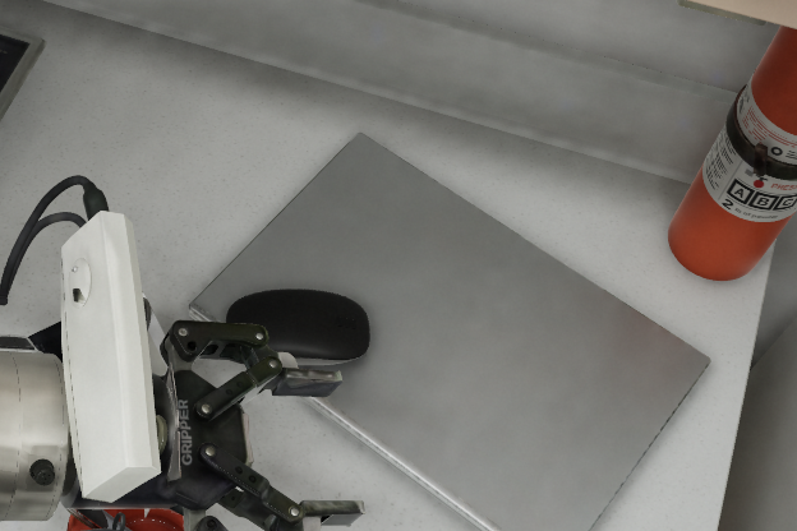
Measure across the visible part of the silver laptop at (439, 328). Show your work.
Physical size ≈ 35.5 cm
Edges: (281, 211), (632, 472)
Size in pixels = √((632 − 281)² + (472 − 211)²) = 437 px
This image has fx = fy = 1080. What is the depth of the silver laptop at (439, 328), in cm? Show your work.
Depth = focal length × physical size / size in pixels = 1080 × 35.5 / 437 = 87.7 cm
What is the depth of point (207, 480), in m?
0.577
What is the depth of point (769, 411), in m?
1.020
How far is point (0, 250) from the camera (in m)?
0.920
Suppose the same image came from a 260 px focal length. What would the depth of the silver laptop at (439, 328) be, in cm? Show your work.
Depth = focal length × physical size / size in pixels = 260 × 35.5 / 437 = 21.1 cm
